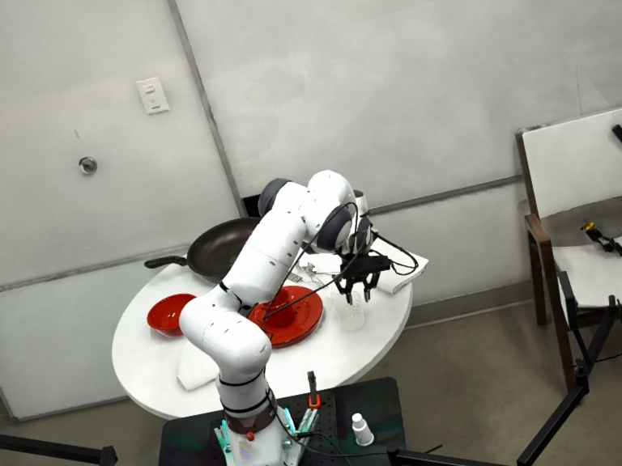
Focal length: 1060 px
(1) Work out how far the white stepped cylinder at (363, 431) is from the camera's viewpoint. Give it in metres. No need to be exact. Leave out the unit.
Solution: 2.4
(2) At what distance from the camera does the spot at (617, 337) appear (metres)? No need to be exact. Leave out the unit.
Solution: 3.7
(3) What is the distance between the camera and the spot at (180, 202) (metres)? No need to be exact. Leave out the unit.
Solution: 3.7
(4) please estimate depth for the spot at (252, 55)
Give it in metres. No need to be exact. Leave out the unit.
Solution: 3.4
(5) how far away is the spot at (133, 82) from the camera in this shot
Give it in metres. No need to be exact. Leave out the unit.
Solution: 3.5
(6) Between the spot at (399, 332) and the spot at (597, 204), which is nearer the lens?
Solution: spot at (399, 332)
